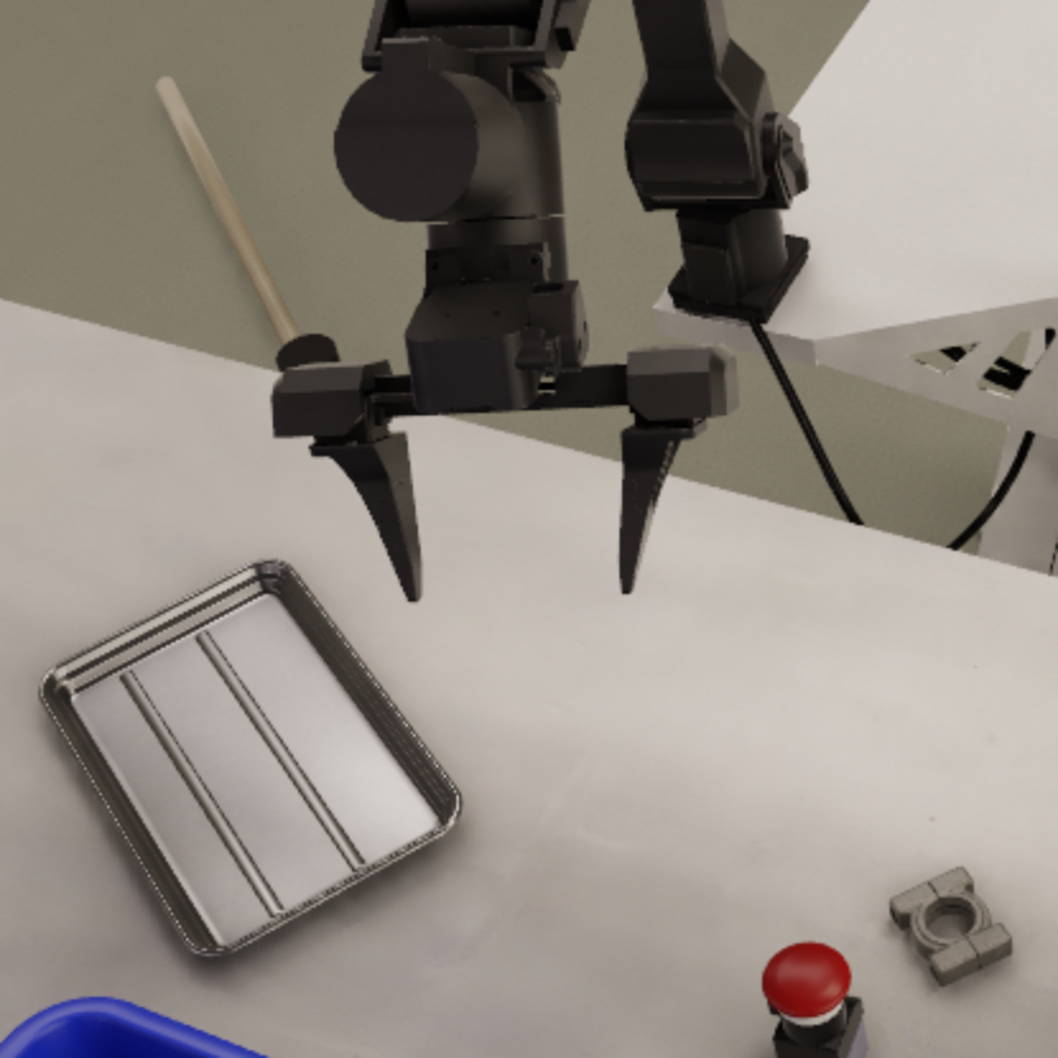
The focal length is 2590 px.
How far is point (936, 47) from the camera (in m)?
1.635
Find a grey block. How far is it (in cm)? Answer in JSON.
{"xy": [952, 959], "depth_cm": 114.5}
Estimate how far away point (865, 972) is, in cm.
116.6
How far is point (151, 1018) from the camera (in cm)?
99.6
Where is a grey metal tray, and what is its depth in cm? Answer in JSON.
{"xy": [223, 827], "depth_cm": 128.8}
